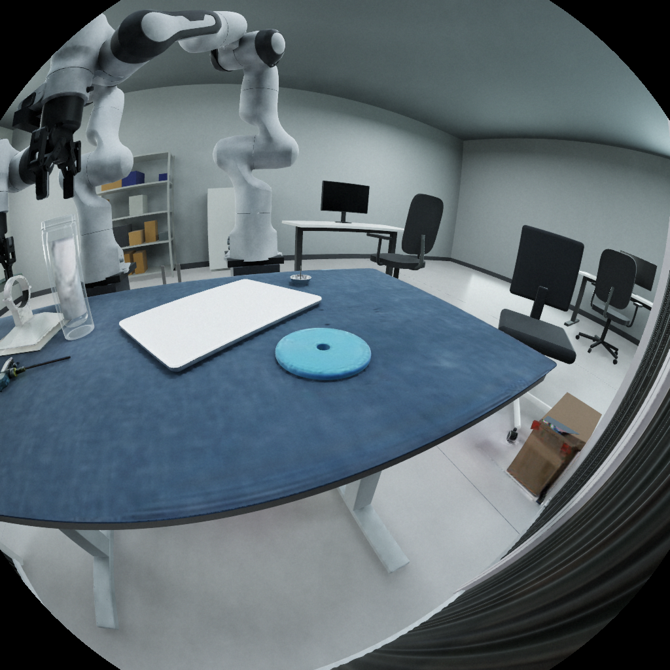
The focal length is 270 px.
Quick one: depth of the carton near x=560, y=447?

27.7 in

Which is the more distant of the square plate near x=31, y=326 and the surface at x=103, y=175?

the surface at x=103, y=175

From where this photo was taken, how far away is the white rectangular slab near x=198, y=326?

13.4 in

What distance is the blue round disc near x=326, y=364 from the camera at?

11.5 in

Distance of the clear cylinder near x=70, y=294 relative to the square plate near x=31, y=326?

6.5 in

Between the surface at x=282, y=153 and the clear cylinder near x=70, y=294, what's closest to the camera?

the clear cylinder near x=70, y=294

